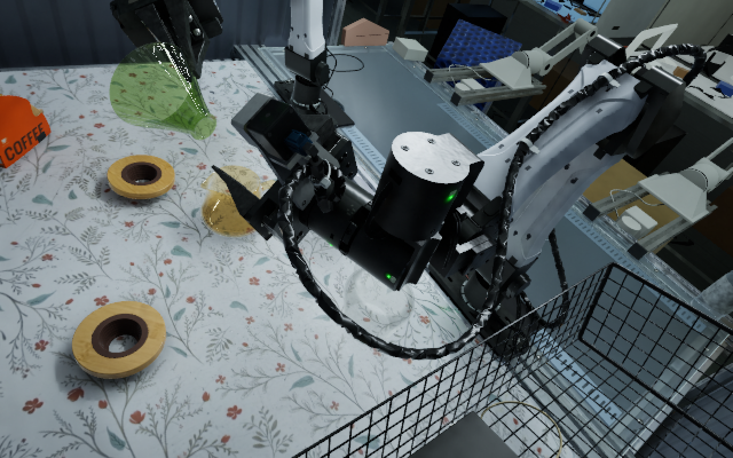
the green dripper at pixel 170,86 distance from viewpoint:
17 inches.
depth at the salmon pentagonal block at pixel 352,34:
52 inches.
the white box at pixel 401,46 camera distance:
54 inches.
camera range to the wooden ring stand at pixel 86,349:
20 inches.
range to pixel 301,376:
23 inches.
